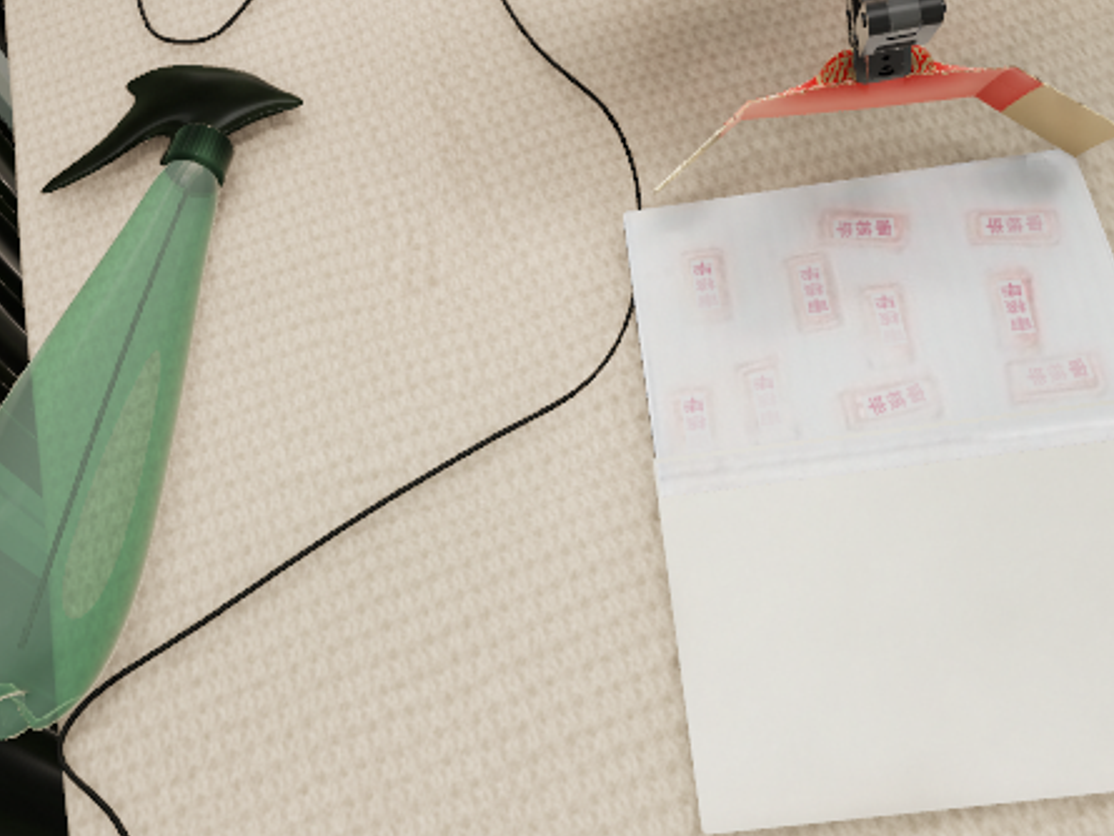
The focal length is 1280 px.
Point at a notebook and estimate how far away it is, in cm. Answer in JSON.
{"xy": [982, 561], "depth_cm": 50.7}
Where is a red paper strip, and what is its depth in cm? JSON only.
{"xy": [1055, 108], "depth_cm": 55.0}
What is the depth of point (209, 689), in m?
0.533
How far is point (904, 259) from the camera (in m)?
0.585
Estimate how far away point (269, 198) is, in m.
0.666
